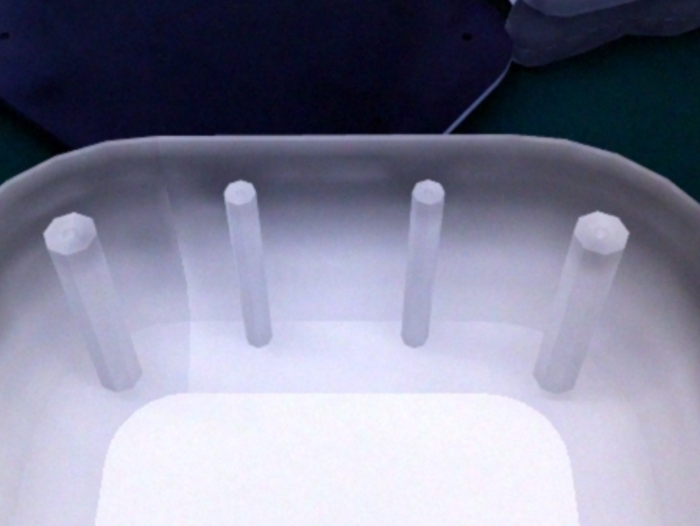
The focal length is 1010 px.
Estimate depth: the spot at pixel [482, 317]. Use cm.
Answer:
14.3 cm
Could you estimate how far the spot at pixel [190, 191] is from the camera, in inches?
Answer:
4.9 in
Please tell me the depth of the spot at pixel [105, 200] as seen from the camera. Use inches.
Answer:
4.9 in
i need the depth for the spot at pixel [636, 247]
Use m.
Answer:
0.123 m
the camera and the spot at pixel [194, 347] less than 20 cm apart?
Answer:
yes
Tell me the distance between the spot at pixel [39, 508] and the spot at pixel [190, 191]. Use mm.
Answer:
45 mm
